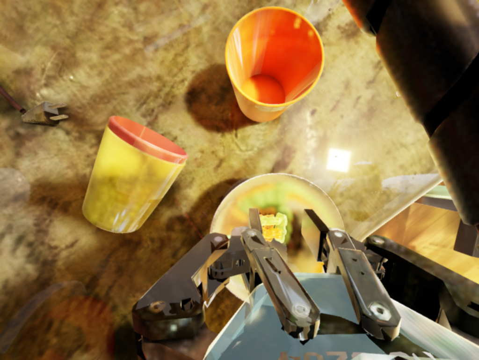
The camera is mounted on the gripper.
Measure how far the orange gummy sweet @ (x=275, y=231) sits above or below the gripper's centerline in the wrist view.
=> You need 1.5 inches down.
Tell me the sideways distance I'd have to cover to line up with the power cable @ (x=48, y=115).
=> 9.1 inches to the left.
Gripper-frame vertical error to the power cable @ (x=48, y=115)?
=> Go 3.2 inches up.
